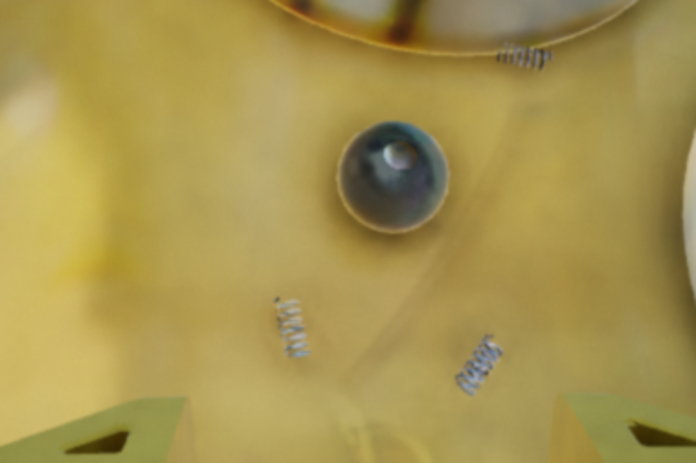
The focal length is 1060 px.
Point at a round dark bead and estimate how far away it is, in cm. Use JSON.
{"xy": [412, 180], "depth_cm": 16.4}
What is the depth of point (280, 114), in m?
0.187
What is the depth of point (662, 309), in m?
0.176
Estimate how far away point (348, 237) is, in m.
0.177
